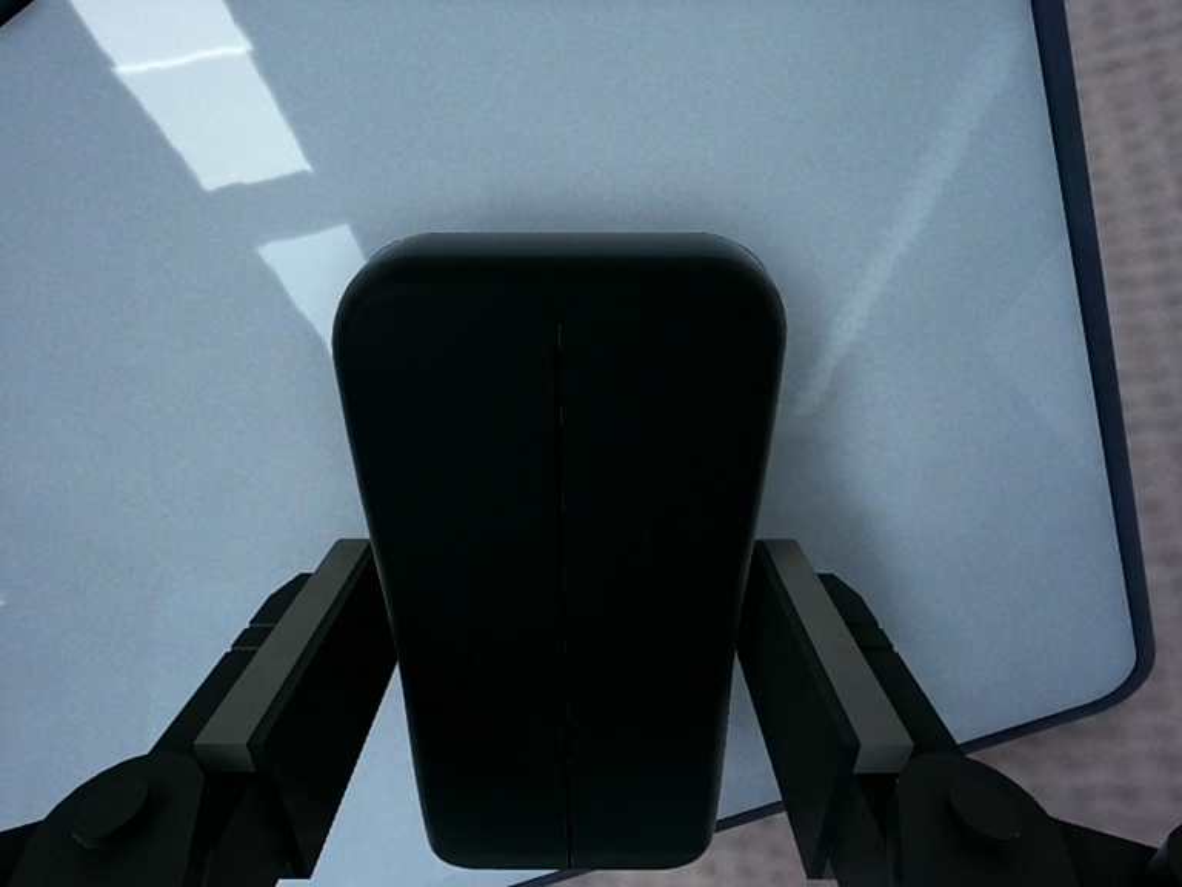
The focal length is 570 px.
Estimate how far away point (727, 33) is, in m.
0.08
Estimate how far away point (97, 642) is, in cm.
13.1
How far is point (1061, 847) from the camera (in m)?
0.04
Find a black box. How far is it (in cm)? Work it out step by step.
Location: (484, 430)
Endpoints: (374, 551), (752, 551)
Span in the image = 752 − 374 = 378 px
True span ≈ 4.7 cm
Distance from the camera = focal length × true span / span in the image = 570 × 4.7 / 378 = 7.1 cm
